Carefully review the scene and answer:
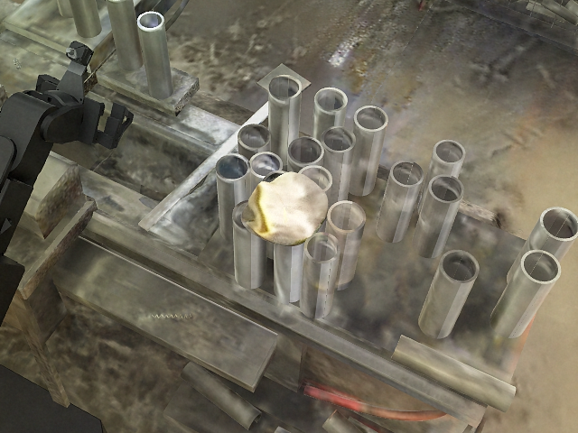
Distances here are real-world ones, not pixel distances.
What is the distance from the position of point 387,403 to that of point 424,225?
344 mm

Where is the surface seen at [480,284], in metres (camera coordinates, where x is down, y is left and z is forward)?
(0.107, -0.300, 1.195)

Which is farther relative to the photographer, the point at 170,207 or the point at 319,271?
the point at 170,207

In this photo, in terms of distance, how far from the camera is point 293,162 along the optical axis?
44.11 inches

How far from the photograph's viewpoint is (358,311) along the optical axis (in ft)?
3.809

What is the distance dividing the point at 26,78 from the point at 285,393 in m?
0.741

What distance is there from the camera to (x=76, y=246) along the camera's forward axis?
131.6cm

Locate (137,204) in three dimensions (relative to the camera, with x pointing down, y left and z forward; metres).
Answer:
(-0.021, 0.256, 1.292)

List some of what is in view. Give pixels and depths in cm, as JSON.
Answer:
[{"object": "tube", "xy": [152, 43], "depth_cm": 127.0}]

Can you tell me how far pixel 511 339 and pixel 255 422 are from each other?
514 millimetres

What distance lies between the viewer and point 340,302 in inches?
46.01

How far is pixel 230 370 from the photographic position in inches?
48.05

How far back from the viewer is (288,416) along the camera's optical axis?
140.7 cm

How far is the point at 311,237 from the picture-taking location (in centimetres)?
103.5

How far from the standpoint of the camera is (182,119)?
1403 millimetres

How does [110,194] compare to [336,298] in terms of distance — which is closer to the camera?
[336,298]

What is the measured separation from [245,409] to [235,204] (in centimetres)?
44.7

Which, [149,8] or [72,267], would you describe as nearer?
[72,267]
